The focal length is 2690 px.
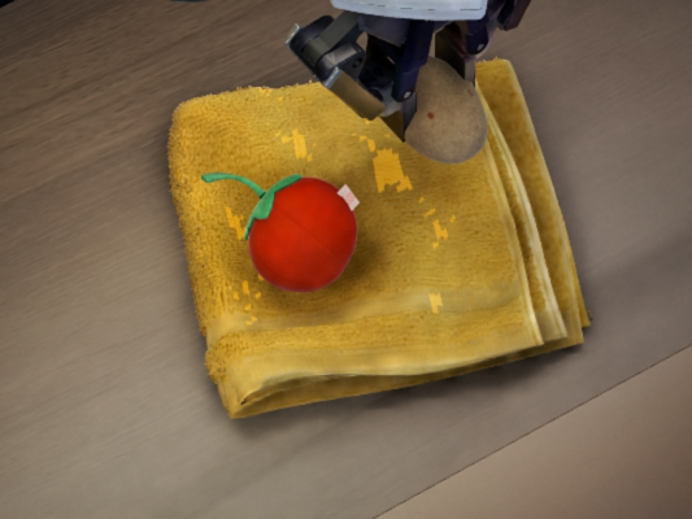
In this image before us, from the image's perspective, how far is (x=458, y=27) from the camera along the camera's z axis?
124.3cm

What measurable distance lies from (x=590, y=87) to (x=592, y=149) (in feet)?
0.123

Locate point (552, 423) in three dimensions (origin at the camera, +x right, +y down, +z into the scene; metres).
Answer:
(0.084, 0.067, 1.100)

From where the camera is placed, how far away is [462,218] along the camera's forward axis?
1.286 meters

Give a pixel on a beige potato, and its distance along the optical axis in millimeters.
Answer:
[452,112], 1245 millimeters

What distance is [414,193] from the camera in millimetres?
1288

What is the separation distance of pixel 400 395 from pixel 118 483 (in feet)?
0.451

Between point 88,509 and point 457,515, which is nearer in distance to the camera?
point 457,515

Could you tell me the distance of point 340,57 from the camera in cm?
117.3

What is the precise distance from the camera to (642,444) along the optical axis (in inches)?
43.13

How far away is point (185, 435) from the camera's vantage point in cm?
124.2

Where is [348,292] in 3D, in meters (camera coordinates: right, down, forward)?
(0.001, 0.016, 1.260)

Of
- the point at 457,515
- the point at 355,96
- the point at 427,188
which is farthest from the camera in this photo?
the point at 427,188

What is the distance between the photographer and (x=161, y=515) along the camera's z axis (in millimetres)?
1220

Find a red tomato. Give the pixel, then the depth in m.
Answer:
(313, 230), 1.223 m

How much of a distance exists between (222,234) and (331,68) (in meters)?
0.145

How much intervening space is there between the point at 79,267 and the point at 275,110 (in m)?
0.122

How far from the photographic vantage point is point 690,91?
1.344 metres

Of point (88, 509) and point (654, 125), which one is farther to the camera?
point (654, 125)
